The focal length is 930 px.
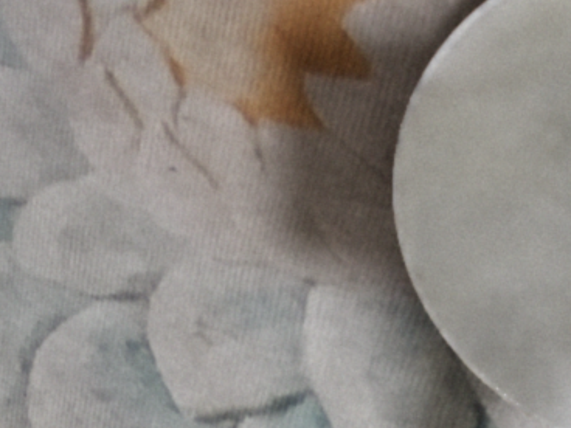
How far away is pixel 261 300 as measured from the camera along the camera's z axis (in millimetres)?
294

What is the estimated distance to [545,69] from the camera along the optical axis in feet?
0.69

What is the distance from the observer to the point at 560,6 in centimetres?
19.2

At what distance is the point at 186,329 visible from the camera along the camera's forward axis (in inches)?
12.28

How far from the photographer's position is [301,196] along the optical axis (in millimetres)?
274

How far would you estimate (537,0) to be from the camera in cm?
18.6

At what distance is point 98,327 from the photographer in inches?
12.95

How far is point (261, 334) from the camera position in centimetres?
29.9

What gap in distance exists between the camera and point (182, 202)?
29.3cm
